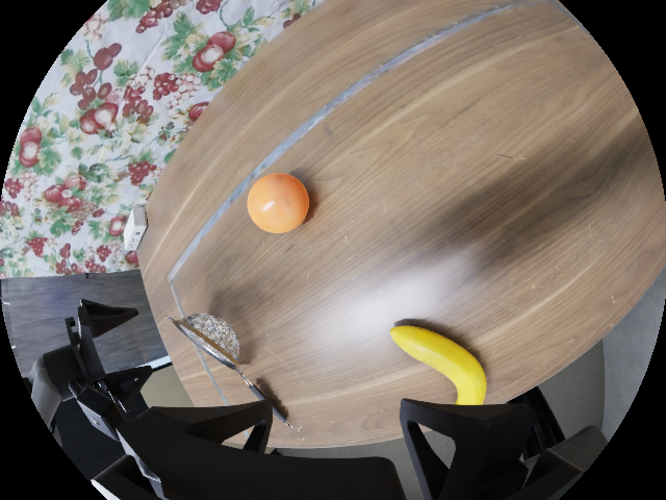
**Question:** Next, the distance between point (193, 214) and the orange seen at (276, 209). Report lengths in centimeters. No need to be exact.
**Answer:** 29

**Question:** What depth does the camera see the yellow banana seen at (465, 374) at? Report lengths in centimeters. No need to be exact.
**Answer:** 19

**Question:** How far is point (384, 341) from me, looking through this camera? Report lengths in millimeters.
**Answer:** 266

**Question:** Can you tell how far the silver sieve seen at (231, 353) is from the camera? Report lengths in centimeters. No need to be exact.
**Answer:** 31

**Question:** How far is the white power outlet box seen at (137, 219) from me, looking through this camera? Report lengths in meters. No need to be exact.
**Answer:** 0.50

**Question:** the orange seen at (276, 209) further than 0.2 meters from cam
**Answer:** yep

